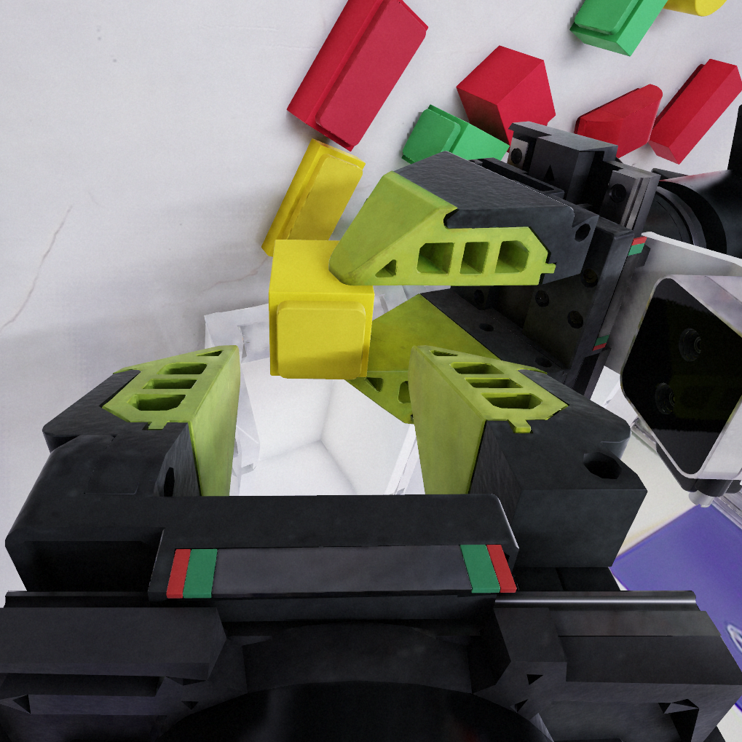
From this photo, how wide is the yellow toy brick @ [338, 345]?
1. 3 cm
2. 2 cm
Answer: 1
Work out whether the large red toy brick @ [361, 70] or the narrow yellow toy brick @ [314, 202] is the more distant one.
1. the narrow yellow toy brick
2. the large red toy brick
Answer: 1
